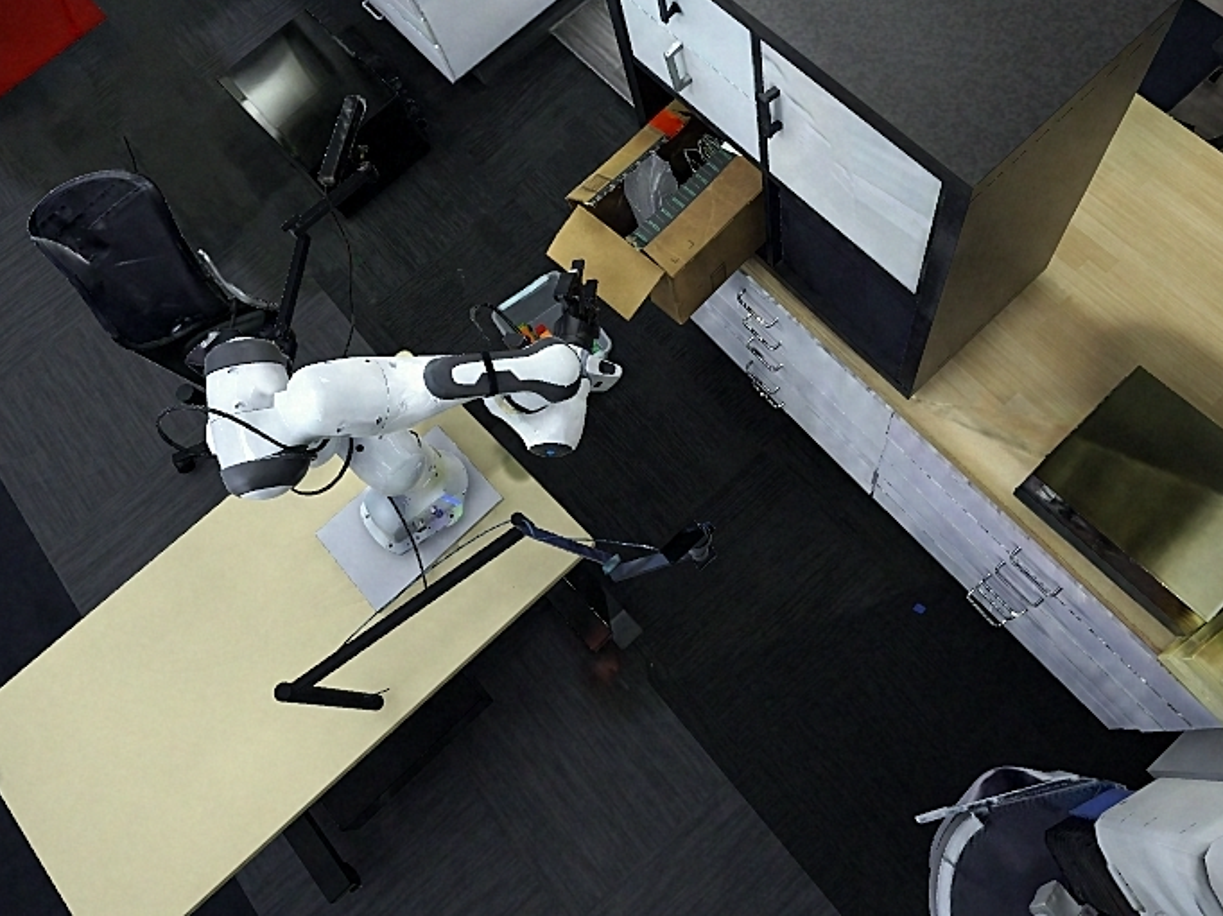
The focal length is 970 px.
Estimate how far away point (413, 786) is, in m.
2.587
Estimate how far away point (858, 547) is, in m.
2.632
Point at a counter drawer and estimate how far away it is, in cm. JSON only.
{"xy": [924, 511], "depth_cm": 221.5}
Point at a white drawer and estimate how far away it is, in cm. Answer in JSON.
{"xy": [725, 108], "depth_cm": 159.8}
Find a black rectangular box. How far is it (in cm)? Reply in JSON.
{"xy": [1179, 524], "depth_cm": 156.7}
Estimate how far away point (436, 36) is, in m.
3.075
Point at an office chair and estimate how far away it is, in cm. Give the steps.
Position in the image: (110, 217)
Edges: (100, 324), (184, 238)
Size in pixels = sqrt((184 - 100)**2 + (324 - 238)**2) = 120 px
True size ~ 27.8 cm
Depth = focal length * true size / size in pixels = 970 * 27.8 / 120 = 224.7 cm
